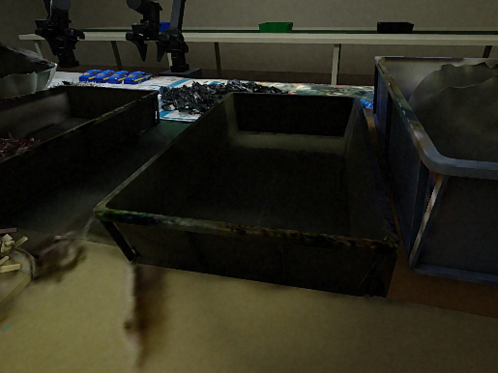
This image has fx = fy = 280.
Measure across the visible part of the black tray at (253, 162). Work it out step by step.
Real size ≈ 29.5 cm
Opposite edges: (144, 164), (388, 201)
Size in the image = √((388 − 144)² + (201 − 164)²) = 247 px
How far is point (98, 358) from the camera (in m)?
0.242
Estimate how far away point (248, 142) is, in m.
0.613
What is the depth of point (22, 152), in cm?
40.5
